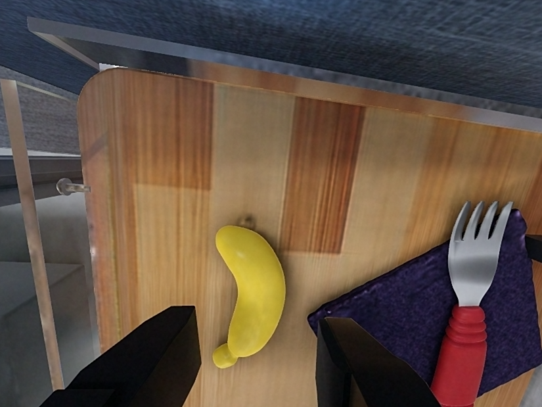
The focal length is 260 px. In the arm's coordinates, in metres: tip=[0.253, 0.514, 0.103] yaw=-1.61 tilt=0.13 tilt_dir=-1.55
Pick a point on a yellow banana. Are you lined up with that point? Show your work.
Yellow banana: pixel (250, 249)
Spot straight below the gripper: (255, 308)
Error right in the picture: about -0.002 m
Error up in the picture: about 0.025 m
Picture right, in the arm's axes = (cos(yaw), sin(yaw)) = (cos(-1.61), sin(-1.61)) = (-0.039, -0.999)
Picture up, in the arm's axes = (-sin(yaw), cos(yaw)) = (0.999, -0.039)
Move = error right * picture right + error up * picture up = -0.002 * (-0.039, -0.999) + 0.025 * (0.999, -0.039) = (0.025, 0.001) m
New position = tip + move = (0.253, 0.514) + (0.025, 0.001) = (0.278, 0.515) m
Distance to move = sqrt(0.025^2 + 0.001^2) = 0.025 m
Lined up (within 0.02 m)? 0.025 >= 0.02, so no
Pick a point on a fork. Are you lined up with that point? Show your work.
Fork: pixel (479, 254)
Spot straight below the gripper: (255, 308)
Error right in the picture: about 0.107 m
Error up in the picture: about 0.015 m
Picture right, in the arm's axes = (cos(yaw), sin(yaw)) = (cos(-1.61), sin(-1.61)) = (-0.039, -0.999)
Picture up, in the arm's axes = (-sin(yaw), cos(yaw)) = (0.999, -0.039)
Move = error right * picture right + error up * picture up = 0.107 * (-0.039, -0.999) + 0.015 * (0.999, -0.039) = (0.011, -0.107) m
New position = tip + move = (0.253, 0.514) + (0.011, -0.107) = (0.264, 0.407) m
Distance to move = sqrt(0.011^2 + (-0.107)^2) = 0.108 m
Lined up (within 0.02 m)? 0.108 >= 0.02, so no
